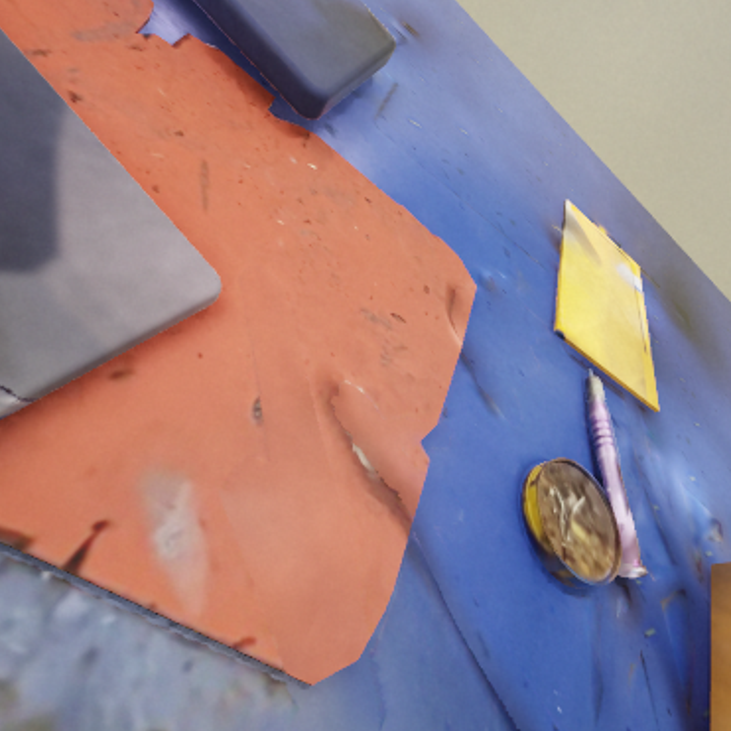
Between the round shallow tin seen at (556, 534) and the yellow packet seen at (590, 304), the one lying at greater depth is the yellow packet.
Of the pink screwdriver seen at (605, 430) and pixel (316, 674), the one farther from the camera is the pink screwdriver seen at (605, 430).
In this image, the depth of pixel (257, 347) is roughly 144 millimeters.
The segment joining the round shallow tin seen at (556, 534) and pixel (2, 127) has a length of 219 millimeters.
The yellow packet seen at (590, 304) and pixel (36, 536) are 306 millimeters apart.
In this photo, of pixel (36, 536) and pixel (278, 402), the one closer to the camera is pixel (36, 536).
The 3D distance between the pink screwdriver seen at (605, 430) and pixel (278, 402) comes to 172 millimeters.
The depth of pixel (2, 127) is 129 millimeters.
